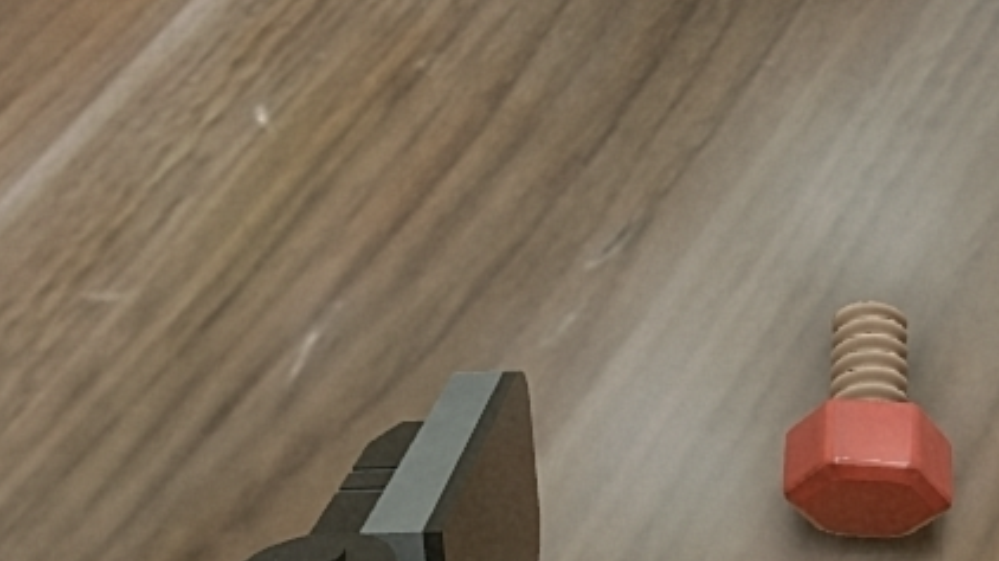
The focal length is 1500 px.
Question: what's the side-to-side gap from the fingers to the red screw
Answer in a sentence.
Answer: Relative to the jaws, the side-to-side position of the red screw is 0.5 inches to the right.

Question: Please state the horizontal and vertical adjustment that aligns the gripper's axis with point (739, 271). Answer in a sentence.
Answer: The gripper should go 0.3 inches to the left and 0.5 inches down.

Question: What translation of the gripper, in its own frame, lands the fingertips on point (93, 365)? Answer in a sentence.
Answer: Move 4.5 inches to the left, 1.1 inches down and 3.6 inches forward.

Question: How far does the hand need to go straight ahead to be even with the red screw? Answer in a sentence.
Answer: To be level with the red screw, the gripper must still advance 2.4 inches.

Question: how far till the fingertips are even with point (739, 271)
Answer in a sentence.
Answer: The forward distance from the fingertips along the approach axis to point (739, 271) is 4.0 inches.

